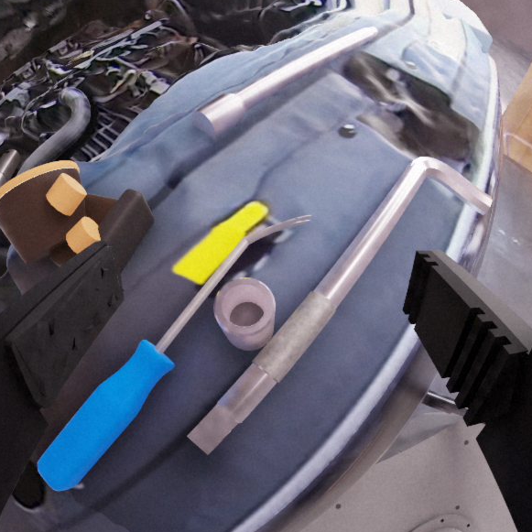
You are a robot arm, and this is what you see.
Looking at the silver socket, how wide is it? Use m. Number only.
0.024
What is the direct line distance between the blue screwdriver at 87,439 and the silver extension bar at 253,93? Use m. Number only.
0.224
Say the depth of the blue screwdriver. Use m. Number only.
0.105
